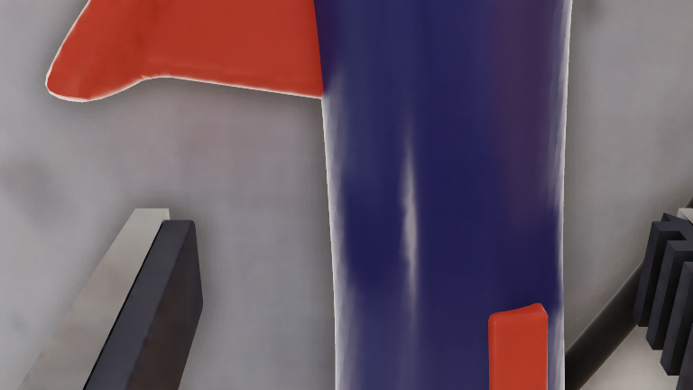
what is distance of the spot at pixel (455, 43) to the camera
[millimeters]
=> 61 mm.
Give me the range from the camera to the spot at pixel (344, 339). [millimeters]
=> 74 mm.
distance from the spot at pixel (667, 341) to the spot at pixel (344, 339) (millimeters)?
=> 32 mm.
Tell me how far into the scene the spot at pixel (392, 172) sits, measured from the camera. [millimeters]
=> 65 mm.
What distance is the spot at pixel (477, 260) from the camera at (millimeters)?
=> 66 mm.
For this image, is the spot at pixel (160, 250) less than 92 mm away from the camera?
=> Yes.
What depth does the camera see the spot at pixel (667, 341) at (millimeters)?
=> 73 mm.
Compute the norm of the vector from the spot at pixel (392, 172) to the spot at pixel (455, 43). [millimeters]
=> 12 mm.
